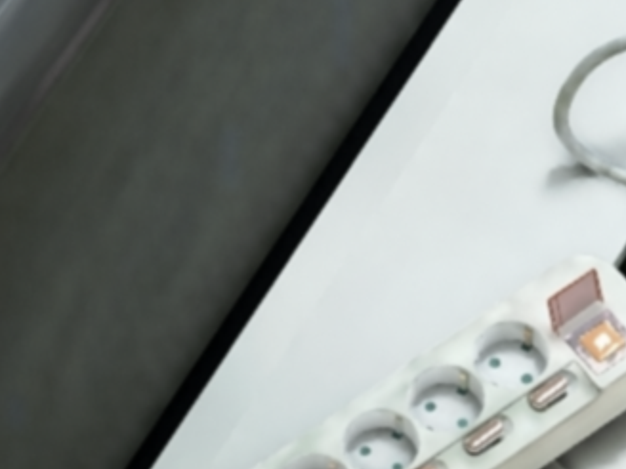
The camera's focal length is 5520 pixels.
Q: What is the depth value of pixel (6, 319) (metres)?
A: The depth is 2.6 meters.
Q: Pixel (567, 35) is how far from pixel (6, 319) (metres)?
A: Estimated: 0.5 meters.
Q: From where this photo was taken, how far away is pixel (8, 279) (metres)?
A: I'd say 2.5 meters.
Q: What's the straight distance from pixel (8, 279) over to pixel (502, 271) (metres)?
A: It comes to 0.4 meters.
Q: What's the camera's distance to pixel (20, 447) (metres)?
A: The depth is 2.7 meters.
